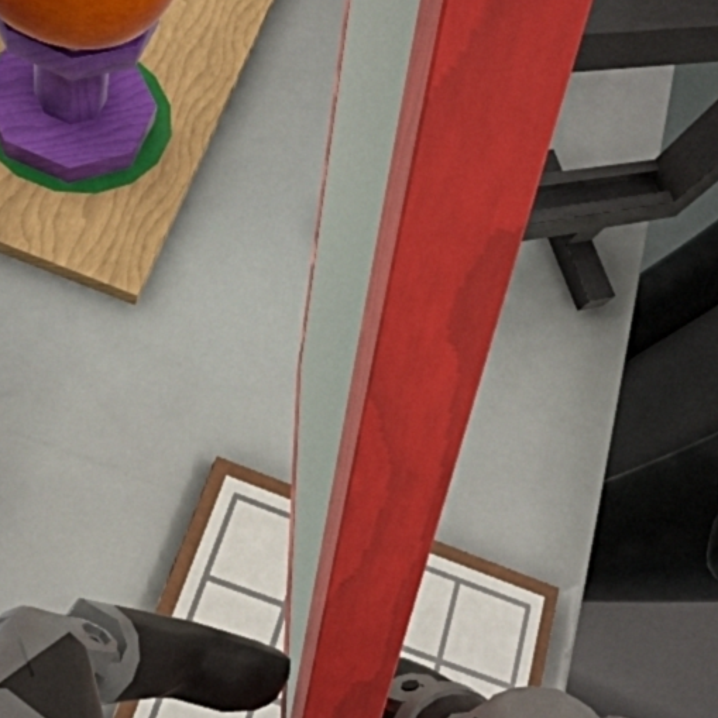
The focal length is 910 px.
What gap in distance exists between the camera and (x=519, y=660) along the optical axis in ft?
1.176

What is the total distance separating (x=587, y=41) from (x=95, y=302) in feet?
0.709

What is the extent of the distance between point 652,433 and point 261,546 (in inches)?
19.97

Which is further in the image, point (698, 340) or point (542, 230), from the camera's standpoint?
point (698, 340)

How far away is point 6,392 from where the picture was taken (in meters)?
0.350

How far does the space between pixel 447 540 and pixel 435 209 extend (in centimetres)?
32.5

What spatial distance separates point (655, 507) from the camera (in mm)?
663

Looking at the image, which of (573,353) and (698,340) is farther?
(698,340)

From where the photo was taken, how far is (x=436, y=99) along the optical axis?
65 mm

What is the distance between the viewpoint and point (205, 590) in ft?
1.093

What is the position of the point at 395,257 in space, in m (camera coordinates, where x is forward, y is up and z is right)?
(0.073, 0.008, 0.003)

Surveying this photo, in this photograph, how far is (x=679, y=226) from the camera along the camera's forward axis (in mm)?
1423

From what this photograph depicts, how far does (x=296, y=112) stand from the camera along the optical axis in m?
0.438

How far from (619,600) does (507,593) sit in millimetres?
452

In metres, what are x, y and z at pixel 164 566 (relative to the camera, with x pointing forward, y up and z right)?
(0.344, -0.077, -0.072)

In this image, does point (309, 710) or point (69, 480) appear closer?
point (309, 710)

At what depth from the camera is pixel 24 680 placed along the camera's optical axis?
9.8 centimetres

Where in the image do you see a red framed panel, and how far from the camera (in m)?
(450, 2), 0.060 m
